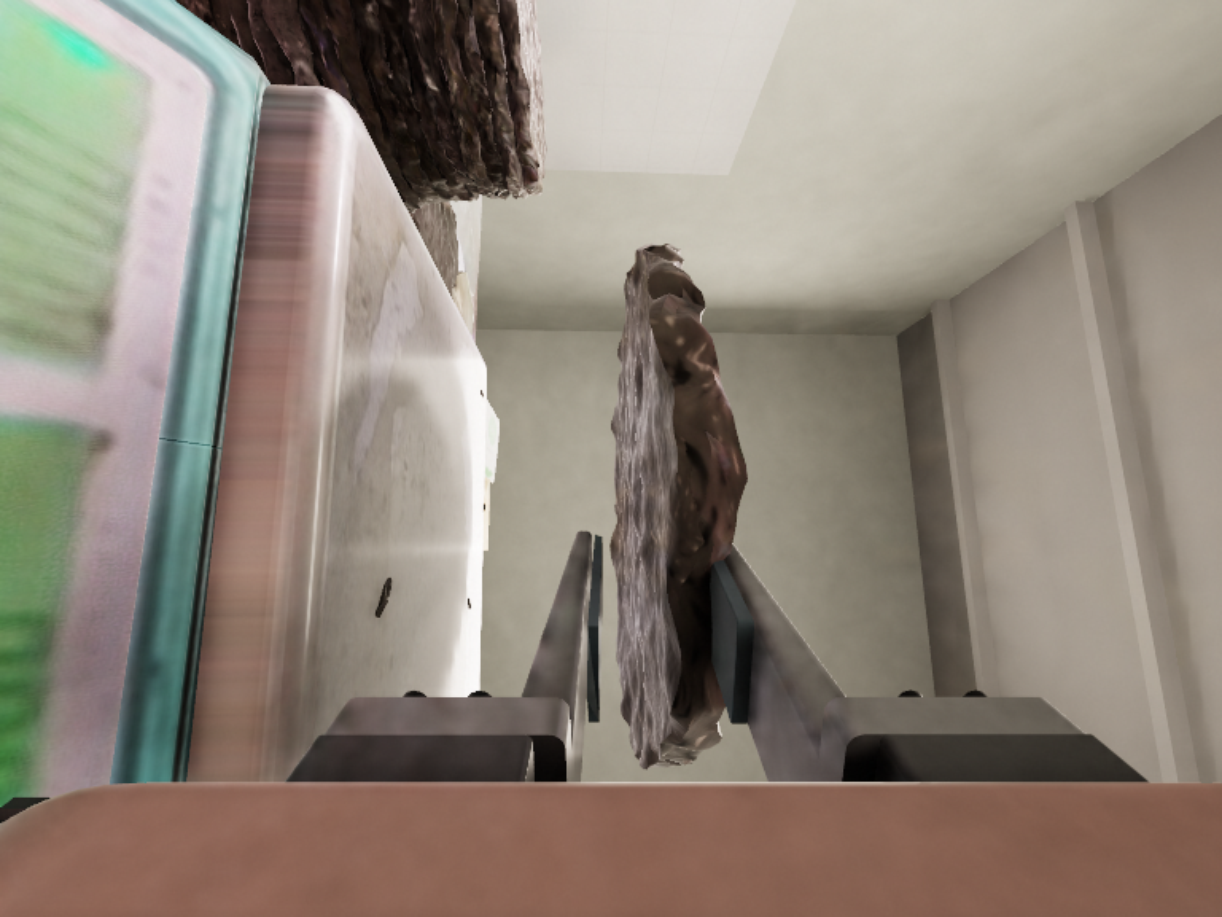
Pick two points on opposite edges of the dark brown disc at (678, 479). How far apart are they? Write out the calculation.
Physical size ~ 13.9 cm
Edges: (675, 765), (681, 257)
Size in pixels = sqrt((681 - 675)**2 + (765 - 257)**2) = 508 px
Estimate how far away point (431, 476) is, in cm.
22.7
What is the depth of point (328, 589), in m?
0.133
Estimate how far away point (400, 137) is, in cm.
32.9
